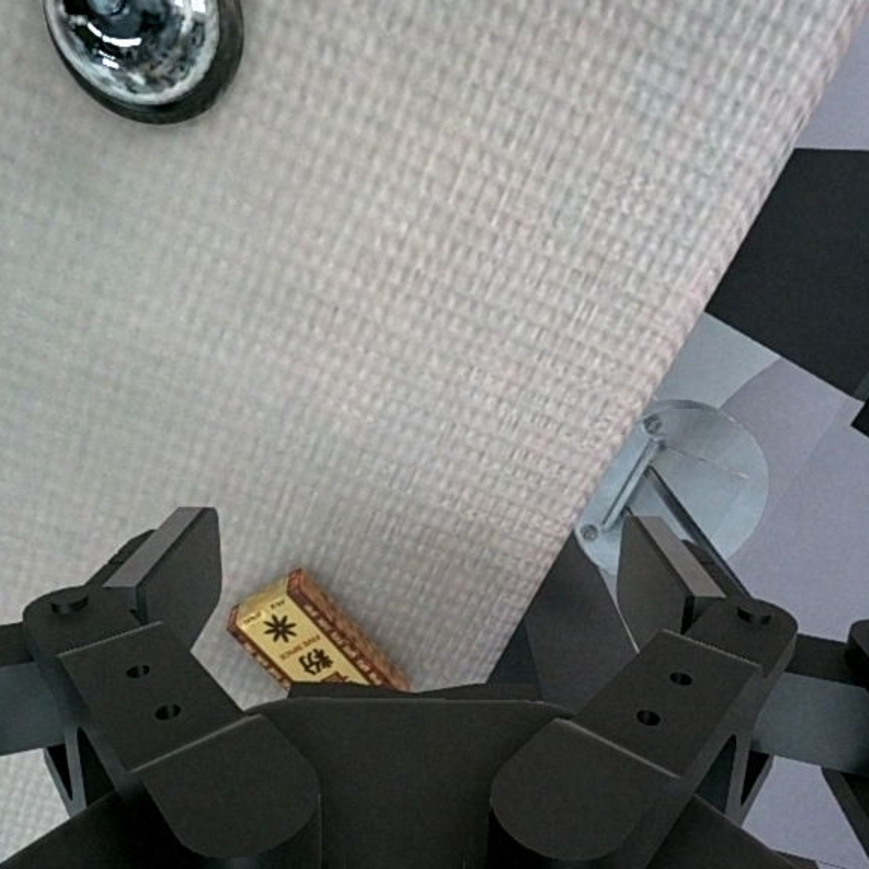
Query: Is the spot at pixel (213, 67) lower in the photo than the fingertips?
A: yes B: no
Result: B
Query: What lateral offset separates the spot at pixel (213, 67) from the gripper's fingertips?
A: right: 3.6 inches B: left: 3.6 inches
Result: B
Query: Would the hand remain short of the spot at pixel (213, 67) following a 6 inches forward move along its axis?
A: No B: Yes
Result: B
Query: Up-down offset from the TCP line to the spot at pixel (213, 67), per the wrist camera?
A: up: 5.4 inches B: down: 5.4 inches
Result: A
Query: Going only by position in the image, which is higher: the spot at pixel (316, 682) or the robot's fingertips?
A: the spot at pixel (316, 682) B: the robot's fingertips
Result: B
